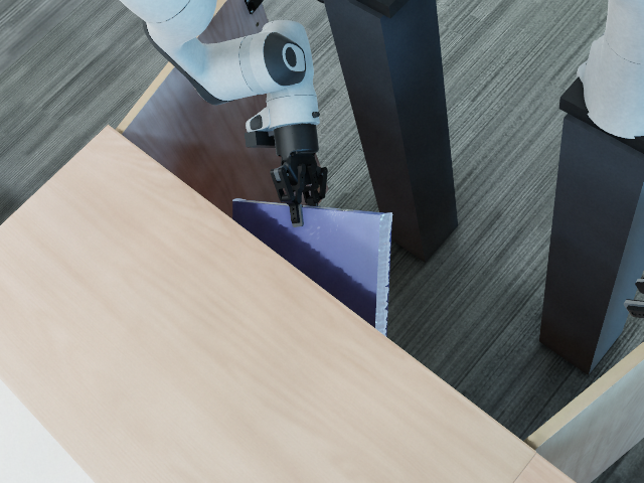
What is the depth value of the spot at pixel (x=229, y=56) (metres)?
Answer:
1.31 m
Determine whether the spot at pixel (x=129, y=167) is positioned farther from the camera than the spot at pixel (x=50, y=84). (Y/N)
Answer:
N
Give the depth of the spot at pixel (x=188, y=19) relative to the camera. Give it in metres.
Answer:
1.10 m
